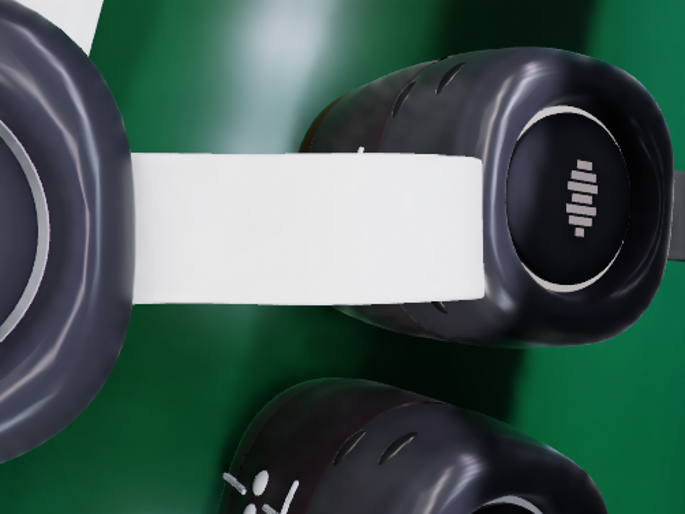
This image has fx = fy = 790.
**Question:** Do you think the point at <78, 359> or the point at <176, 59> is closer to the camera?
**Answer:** The point at <78, 359>

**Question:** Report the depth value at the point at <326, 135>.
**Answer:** 31.7 cm

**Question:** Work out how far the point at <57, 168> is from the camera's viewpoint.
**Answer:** 16.4 cm

